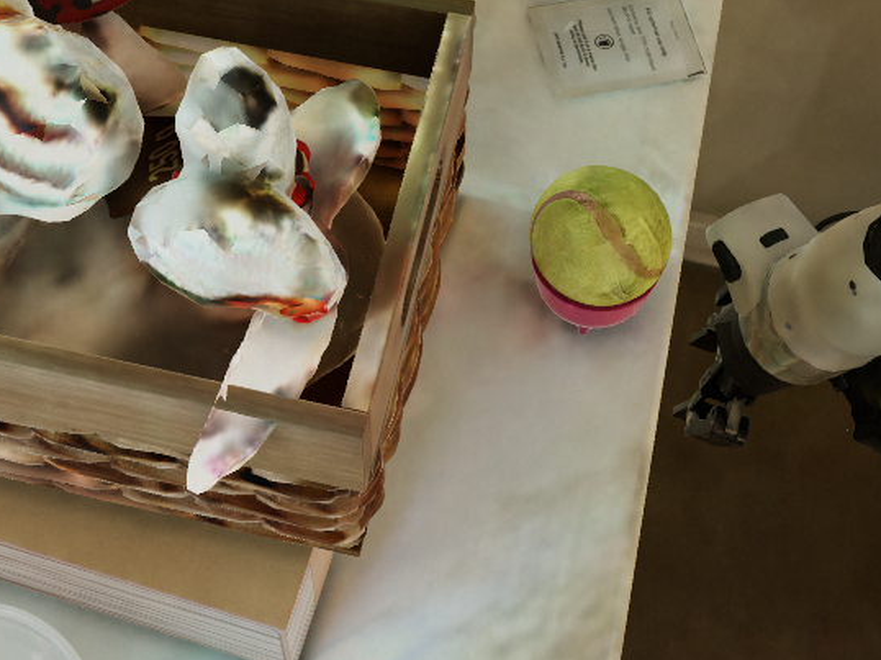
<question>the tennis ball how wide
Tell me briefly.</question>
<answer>I'd say 62 mm.</answer>
